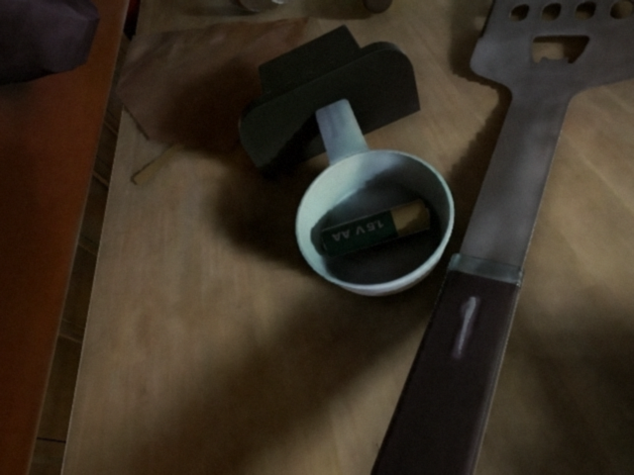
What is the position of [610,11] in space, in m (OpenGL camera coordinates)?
(0.168, 0.130, -0.226)

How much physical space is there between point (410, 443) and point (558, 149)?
0.153 m

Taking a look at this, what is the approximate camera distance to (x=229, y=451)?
167mm

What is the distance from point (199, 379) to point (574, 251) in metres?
0.176

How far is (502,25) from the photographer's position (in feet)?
0.783

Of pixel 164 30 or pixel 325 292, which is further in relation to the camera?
pixel 164 30

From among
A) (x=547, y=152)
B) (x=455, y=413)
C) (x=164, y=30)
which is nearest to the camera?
(x=455, y=413)

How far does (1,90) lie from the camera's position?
0.238 feet

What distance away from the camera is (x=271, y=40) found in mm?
333

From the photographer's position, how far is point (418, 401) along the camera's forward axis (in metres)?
0.129

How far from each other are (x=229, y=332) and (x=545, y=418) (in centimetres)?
13.8

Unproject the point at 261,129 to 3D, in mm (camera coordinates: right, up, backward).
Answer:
(-31, 60, -220)

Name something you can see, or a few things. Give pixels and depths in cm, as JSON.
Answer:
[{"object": "thin brown sheet", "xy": [196, 99], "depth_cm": 32.2}, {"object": "long spatula", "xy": [510, 202], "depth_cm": 17.6}, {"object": "battery", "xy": [365, 226], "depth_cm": 18.0}]

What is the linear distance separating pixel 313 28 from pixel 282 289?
0.236 metres

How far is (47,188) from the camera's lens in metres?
0.074

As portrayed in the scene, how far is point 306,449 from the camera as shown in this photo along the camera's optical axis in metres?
0.157

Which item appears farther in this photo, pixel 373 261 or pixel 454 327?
pixel 373 261

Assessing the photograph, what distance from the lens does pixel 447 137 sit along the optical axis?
218mm
